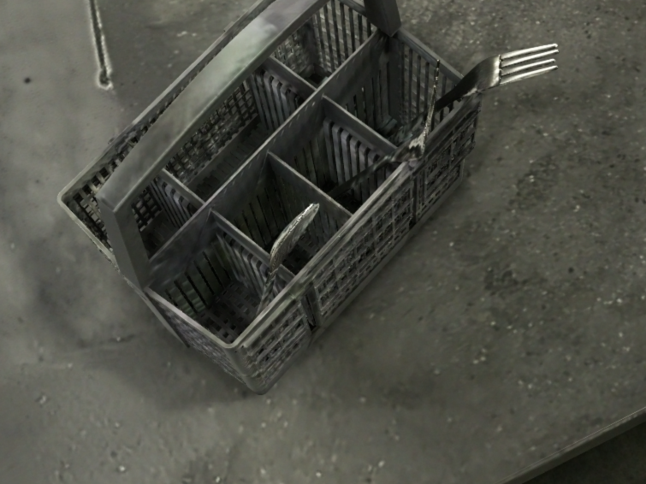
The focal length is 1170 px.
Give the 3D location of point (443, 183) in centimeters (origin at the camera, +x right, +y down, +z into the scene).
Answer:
(8.0, -3.9, 77.3)

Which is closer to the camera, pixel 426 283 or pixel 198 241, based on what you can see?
pixel 198 241

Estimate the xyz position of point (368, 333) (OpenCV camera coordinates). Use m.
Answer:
(0.030, 0.061, 0.768)

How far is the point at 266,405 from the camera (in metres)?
0.76

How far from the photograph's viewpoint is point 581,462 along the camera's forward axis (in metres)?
1.67

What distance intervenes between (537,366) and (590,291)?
0.06 m

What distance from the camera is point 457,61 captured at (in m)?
0.84

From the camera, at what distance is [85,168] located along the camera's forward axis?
2.297 ft

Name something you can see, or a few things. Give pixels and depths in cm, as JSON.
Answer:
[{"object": "metal spoon", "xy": [299, 222], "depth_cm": 64.6}, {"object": "metal fork", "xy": [472, 85], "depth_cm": 68.5}, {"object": "dark grey cutlery basket", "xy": [340, 127], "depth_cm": 73.3}]

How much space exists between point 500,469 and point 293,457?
13.1 cm

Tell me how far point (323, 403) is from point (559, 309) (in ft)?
0.54

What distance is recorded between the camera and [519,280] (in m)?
0.77

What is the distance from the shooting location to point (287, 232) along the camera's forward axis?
62.5 centimetres

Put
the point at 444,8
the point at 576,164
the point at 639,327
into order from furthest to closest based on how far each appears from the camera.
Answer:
the point at 444,8 > the point at 576,164 > the point at 639,327

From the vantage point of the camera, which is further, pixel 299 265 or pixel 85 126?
pixel 85 126

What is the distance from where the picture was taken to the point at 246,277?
756 millimetres

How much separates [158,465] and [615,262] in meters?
0.33

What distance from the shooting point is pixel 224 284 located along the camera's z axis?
780mm
